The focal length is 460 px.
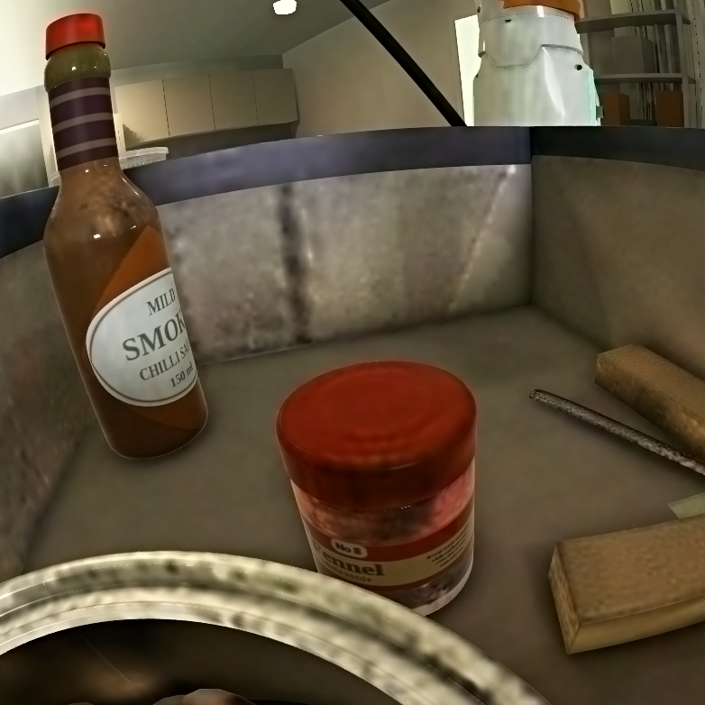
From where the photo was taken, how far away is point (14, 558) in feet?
0.38

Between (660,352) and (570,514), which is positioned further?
(660,352)

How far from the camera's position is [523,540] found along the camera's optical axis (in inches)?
4.64

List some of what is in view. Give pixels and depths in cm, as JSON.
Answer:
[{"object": "wooden block", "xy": [675, 560], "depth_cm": 8.3}, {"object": "utensil", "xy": [616, 430], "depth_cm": 14.7}, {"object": "hot sauce bottle", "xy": [91, 277], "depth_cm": 14.1}]

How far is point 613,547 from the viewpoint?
92 mm

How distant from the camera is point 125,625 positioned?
0.171 feet

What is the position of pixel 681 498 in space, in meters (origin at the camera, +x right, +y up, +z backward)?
(0.104, -0.048, -0.115)

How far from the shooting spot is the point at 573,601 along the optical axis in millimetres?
82

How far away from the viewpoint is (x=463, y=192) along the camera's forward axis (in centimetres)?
24.4

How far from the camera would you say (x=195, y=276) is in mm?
235

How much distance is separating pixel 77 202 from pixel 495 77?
0.43 m

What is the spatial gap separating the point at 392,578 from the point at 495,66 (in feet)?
1.58

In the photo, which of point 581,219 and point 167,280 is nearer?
point 167,280

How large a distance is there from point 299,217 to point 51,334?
13.8 cm

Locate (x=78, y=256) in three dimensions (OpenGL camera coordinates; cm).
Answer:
(-9.4, 3.2, -13.7)

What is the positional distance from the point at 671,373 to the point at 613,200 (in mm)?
90

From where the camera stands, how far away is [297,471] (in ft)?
0.29

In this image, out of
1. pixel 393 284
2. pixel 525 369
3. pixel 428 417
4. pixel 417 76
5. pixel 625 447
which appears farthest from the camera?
pixel 417 76
